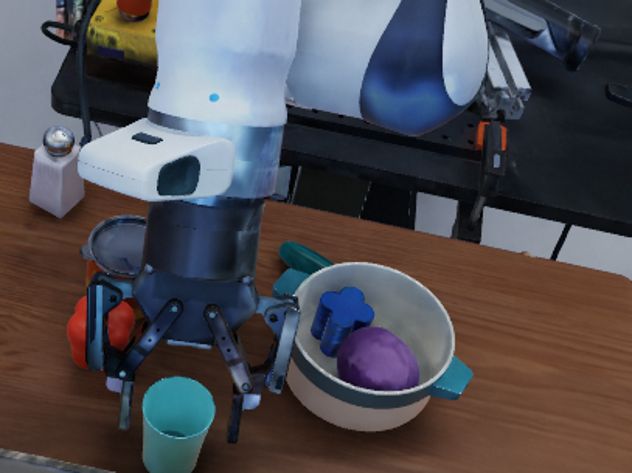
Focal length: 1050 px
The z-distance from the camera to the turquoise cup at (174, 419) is 745 millimetres.
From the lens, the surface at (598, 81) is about 1172 millimetres away.
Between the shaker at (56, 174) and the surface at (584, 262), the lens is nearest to the shaker at (56, 174).
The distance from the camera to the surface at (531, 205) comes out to 1018 millimetres.
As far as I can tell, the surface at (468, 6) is 657 millimetres from the camera.
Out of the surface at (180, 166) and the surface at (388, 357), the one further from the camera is the surface at (388, 357).
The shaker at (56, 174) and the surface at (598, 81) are 618 millimetres apart.
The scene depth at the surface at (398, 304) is 851 millimetres.
